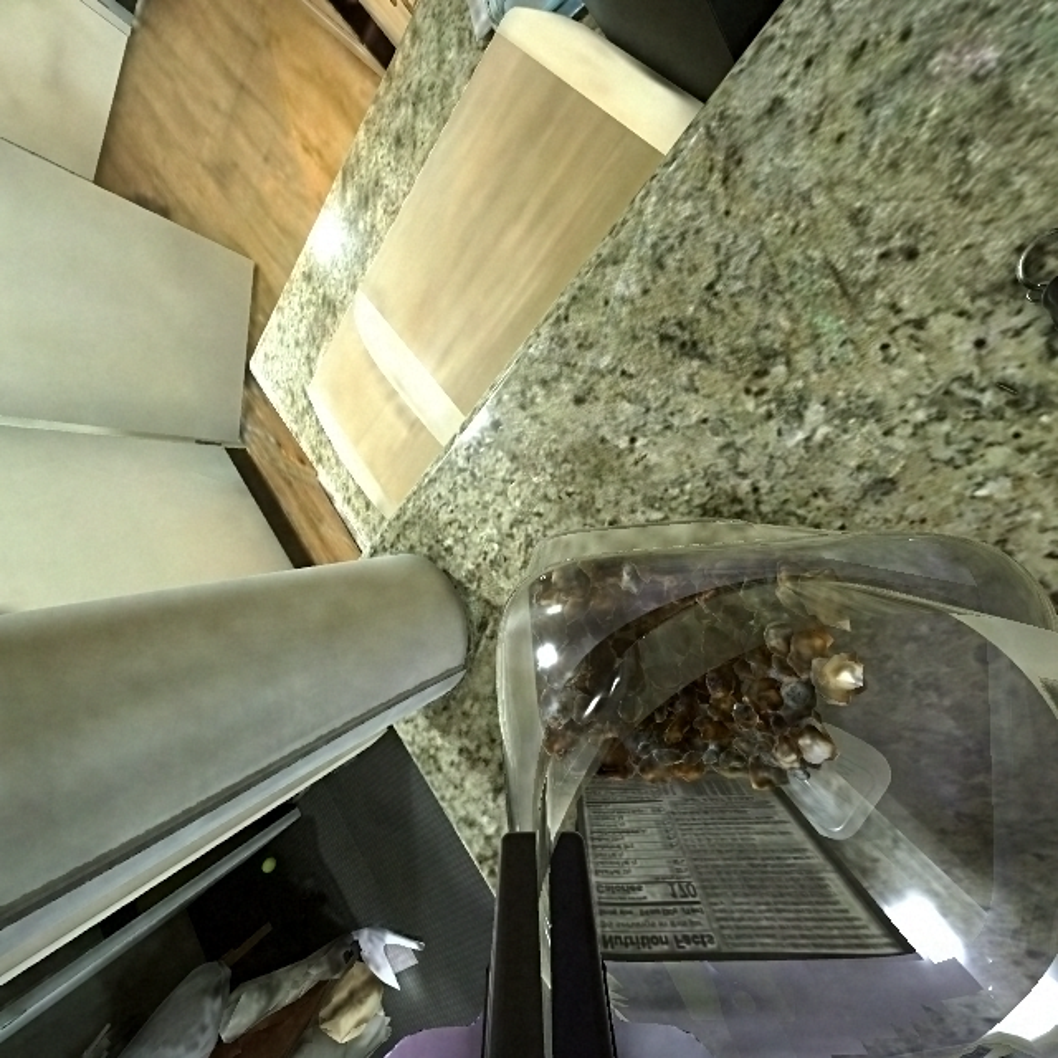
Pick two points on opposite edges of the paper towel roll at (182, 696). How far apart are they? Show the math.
True span ≈ 12.3 cm
Opposite edges: (122, 595), (248, 806)
Apparent span = √((248 − 122)² + (806 − 595)²) = 246 px
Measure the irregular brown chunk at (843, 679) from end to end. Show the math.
True span ≈ 1.8 cm
Opposite edges: (811, 684), (864, 676)
Apparent span = √((864 − 811)² + (684 − 676)²) = 54 px
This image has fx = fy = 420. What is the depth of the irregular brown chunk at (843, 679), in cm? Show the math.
Depth = focal length × true span ÷ apparent span = 420 × 1.8 ÷ 54 = 14.0 cm
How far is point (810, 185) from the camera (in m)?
0.232
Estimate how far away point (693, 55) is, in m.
0.300
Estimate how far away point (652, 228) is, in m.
0.272
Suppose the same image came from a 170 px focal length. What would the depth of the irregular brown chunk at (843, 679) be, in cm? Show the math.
Depth = focal length × true span ÷ apparent span = 170 × 1.8 ÷ 54 = 5.7 cm
